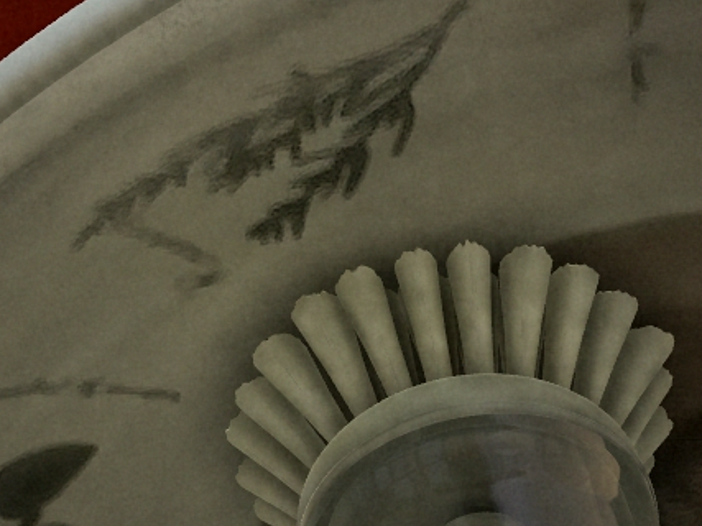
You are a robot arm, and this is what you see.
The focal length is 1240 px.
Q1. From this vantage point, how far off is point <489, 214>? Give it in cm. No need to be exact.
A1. 19 centimeters.

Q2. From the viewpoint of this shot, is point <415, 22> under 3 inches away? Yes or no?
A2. No.

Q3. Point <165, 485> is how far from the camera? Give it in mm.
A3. 215 millimeters.

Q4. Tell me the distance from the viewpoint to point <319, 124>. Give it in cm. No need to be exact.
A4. 17 centimeters.

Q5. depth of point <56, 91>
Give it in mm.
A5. 114 millimeters.

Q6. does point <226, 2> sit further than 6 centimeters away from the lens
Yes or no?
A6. Yes.

